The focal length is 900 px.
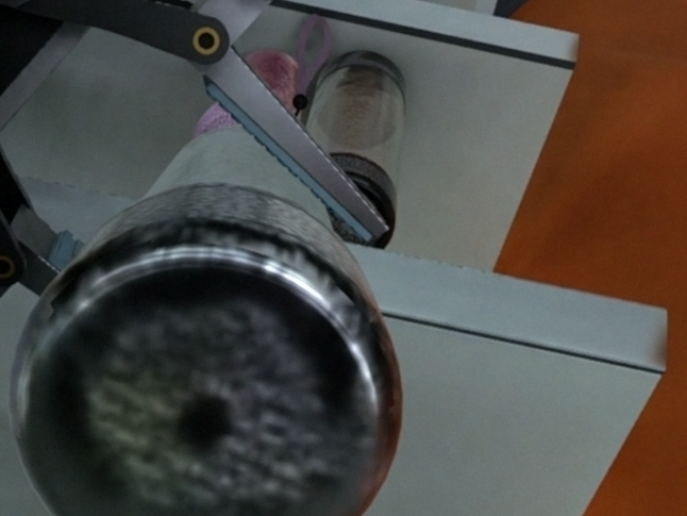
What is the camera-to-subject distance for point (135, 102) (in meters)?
0.774

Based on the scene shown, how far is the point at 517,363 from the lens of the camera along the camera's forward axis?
413 mm

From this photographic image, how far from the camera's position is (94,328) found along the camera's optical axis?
0.429ft

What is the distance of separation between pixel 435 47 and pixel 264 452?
62.6 cm

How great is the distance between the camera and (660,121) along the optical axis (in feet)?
2.917

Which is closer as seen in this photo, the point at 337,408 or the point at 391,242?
the point at 337,408

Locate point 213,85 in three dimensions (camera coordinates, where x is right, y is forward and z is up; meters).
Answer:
(-0.032, 0.222, 0.042)

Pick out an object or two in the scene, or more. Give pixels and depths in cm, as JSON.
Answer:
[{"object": "pink container", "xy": [281, 71], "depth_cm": 69.8}, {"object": "clear bottle", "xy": [348, 89], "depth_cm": 66.8}]

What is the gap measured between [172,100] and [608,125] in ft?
1.473

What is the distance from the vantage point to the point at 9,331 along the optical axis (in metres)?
0.431

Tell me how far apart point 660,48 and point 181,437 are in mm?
999

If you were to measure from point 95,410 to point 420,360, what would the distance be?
0.294 metres

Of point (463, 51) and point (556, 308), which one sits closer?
point (556, 308)

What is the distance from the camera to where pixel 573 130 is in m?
0.990

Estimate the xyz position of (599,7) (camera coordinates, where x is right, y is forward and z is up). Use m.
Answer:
(0.322, 1.190, 0.316)

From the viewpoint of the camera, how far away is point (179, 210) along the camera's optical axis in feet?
0.462

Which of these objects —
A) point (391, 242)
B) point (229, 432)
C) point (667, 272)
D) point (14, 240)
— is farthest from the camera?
point (391, 242)

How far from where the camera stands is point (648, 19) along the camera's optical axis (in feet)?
3.624
